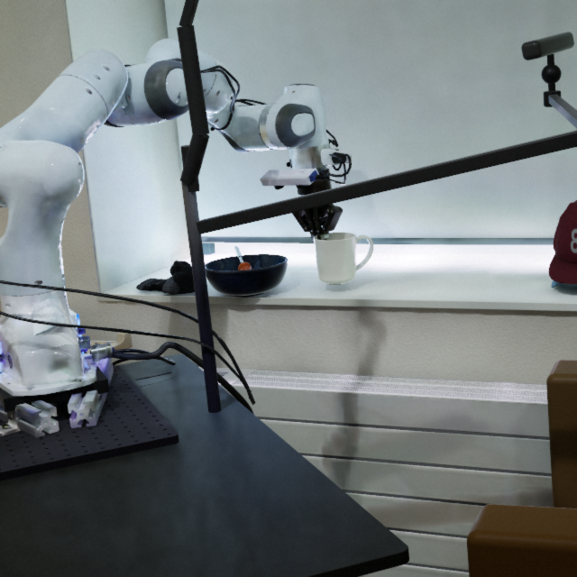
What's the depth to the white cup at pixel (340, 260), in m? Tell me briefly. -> It's about 2.54 m away.
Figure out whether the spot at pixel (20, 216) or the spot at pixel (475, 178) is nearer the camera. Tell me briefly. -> The spot at pixel (20, 216) is closest.
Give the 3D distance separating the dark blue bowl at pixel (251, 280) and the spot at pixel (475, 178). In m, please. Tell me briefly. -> ~0.58 m
